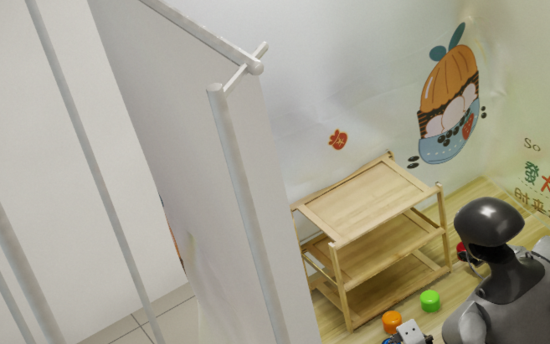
> Camera distance of the spot at (465,57)? A rough figure will do.
About 2.5m.
> Which of the spot at (373,150) and the spot at (100,22) is at the greater distance from the camera?
The spot at (373,150).
> Tell me how far into the scene the spot at (324,247) sits, measured from the camera. A rough figure will do.
About 2.5m.
> Please tell me the depth of the spot at (501,54) as seen from the camera. A rough figure will do.
About 2.5m.
> What's the distance to the spot at (295,133) from the camera position? A rough figure will do.
About 2.3m.
> Depth reading at the spot at (335,123)? A rough figure will do.
About 2.3m.
> If you measured straight from the spot at (465,57) to the spot at (295,133) with a ruler, what would you get? A rough figure will do.
About 0.6m.
